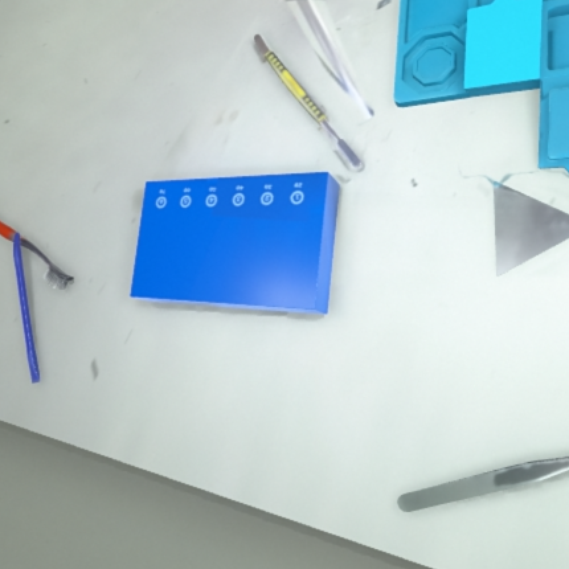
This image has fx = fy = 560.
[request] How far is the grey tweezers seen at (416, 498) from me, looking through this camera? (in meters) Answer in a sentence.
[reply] The estimated depth of the grey tweezers seen at (416, 498) from the camera is 0.345 metres.
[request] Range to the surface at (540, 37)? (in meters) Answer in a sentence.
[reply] The depth of the surface at (540, 37) is 0.353 metres.
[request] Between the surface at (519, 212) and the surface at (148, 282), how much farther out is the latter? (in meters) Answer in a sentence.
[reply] The extra depth of the surface at (148, 282) over the surface at (519, 212) is 0.064 metres.
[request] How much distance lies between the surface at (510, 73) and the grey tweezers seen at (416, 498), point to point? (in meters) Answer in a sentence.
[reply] As the crow flies, the surface at (510, 73) to the grey tweezers seen at (416, 498) is 0.263 metres.
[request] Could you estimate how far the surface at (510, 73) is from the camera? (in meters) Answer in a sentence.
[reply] The range from the camera to the surface at (510, 73) is 0.356 metres.
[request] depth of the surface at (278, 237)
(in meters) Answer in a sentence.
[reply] From where the picture was taken, the surface at (278, 237) is about 0.382 metres away.
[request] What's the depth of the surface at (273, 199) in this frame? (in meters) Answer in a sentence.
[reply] The distance between the lens and the surface at (273, 199) is 0.389 metres.
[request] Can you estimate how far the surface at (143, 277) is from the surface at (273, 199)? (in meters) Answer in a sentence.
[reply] The real-world distance between the surface at (273, 199) and the surface at (143, 277) is approximately 0.117 metres.
